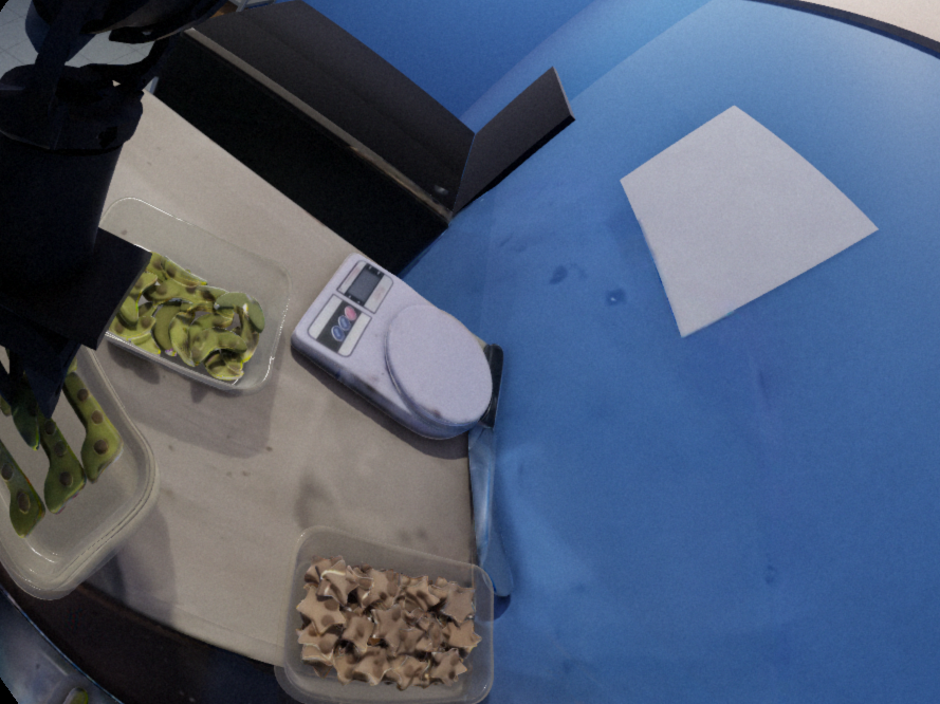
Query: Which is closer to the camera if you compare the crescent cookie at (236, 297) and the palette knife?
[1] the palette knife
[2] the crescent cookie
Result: [2]
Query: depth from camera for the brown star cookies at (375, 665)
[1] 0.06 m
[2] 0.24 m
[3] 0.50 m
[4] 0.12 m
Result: [2]
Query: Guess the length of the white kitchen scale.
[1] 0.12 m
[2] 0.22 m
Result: [2]
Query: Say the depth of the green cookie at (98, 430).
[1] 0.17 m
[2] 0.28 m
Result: [1]
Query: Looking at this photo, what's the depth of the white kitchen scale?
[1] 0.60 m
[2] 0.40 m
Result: [2]
